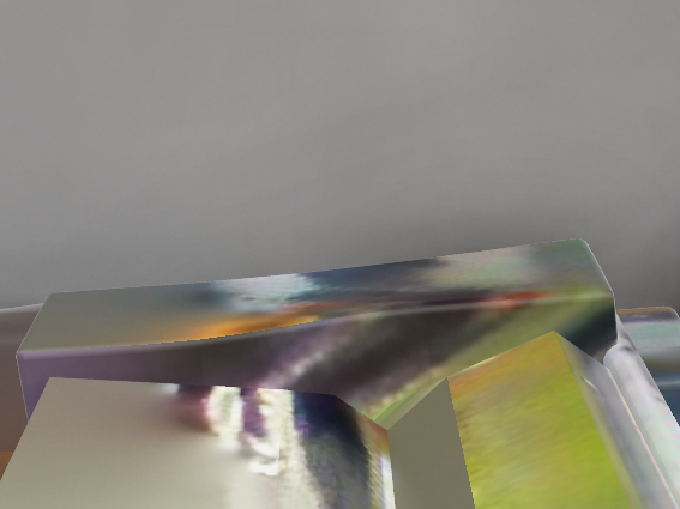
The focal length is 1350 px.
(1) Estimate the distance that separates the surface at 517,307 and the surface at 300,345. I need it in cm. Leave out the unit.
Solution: 16.2
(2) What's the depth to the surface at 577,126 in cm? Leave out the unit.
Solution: 266.1
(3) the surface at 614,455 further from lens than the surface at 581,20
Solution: No.
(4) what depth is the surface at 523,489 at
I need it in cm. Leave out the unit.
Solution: 79.6
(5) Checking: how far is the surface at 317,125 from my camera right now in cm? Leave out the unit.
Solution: 265.6
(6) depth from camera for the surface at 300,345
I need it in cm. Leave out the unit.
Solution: 99.6
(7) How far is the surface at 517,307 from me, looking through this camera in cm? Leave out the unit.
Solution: 99.1
